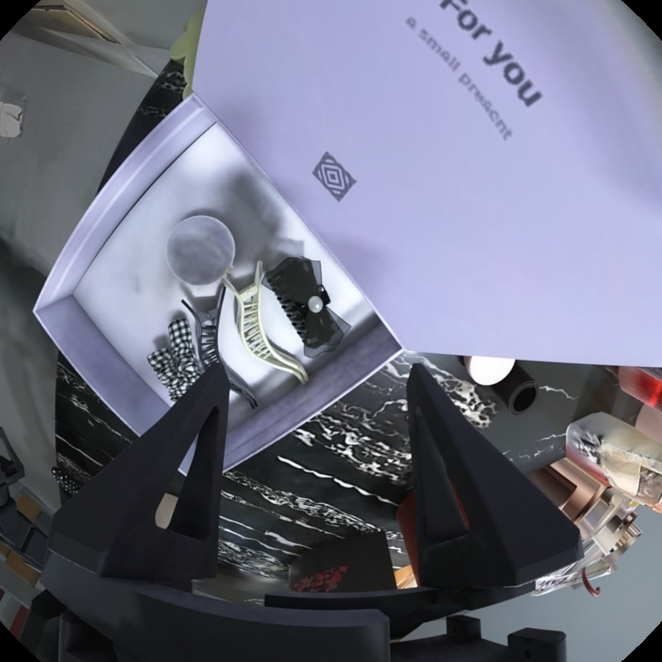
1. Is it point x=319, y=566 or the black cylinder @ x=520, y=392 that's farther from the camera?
point x=319, y=566
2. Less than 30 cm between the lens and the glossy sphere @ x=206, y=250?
Yes.
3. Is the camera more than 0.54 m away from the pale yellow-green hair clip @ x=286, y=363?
No.
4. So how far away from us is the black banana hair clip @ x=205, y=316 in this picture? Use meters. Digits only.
0.220
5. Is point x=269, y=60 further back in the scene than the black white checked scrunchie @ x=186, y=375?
No.
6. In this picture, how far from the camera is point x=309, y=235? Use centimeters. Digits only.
22.5
